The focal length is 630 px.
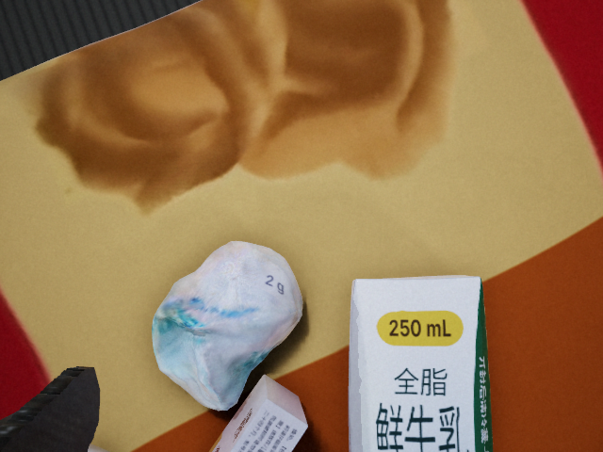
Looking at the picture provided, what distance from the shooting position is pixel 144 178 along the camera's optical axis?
0.296 metres

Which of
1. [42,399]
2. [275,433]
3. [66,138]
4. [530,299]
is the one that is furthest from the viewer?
[66,138]

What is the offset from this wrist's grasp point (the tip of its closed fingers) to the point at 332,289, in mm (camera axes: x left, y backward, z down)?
(-4, -150, 4)

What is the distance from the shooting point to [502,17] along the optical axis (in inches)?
11.75

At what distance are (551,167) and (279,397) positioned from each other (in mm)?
159

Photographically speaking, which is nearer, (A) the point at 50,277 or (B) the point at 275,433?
(B) the point at 275,433

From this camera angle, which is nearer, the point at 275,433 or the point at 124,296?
the point at 275,433

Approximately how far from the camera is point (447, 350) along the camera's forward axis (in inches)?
9.39

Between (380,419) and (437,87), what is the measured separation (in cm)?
15.3

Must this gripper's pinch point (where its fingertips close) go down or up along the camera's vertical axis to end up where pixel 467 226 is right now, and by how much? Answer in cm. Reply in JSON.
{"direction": "up", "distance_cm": 2.4}

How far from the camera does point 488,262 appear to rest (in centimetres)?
28.2

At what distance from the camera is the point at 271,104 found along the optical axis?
0.298 m

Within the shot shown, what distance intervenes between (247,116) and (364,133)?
0.181 feet

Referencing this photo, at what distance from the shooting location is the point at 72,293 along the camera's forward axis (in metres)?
0.289

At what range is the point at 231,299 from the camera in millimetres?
257

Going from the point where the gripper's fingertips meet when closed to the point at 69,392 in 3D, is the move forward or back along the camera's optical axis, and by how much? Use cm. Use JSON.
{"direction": "back", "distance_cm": 2.9}

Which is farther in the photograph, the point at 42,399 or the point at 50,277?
the point at 50,277

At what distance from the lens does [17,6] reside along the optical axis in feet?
2.871

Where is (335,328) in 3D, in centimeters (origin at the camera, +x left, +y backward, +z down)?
(-1.5, -28.1, 4.5)

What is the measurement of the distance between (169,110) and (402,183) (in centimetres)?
11.5

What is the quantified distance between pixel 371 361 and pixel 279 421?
4.1cm

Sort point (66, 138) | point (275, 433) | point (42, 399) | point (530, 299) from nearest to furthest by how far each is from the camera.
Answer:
point (42, 399)
point (275, 433)
point (530, 299)
point (66, 138)

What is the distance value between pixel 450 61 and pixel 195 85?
121 mm

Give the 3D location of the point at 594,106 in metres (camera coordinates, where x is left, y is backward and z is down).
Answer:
(-0.134, -0.290, -0.055)

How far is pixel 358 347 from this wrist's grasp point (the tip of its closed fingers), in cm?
11.2

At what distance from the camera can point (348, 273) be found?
285mm

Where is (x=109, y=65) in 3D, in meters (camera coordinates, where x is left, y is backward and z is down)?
(0.092, -0.305, -0.077)
